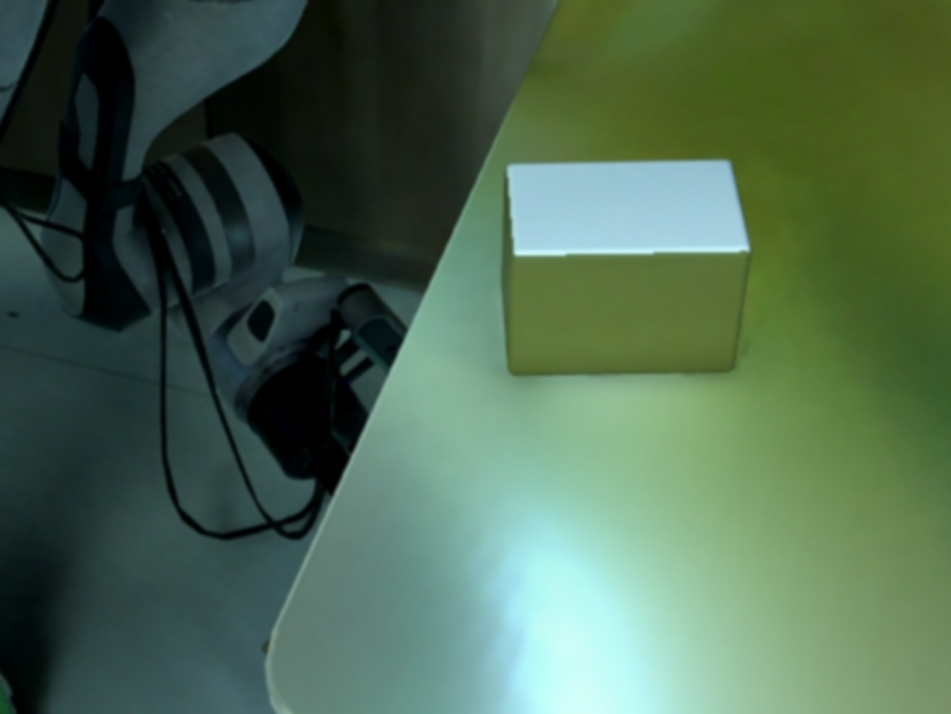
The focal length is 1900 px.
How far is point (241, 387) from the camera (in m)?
1.350
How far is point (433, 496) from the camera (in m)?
0.788
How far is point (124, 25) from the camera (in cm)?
113.4
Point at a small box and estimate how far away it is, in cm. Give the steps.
Location: (683, 264)
Edge pixels: (500, 270), (749, 265)
Span in the image = sqrt((749 - 500)**2 + (270 - 265)**2) = 249 px
Real span ~ 10.5 cm
Depth = focal length * real span / span in the image = 1900 * 10.5 / 249 = 80.1 cm
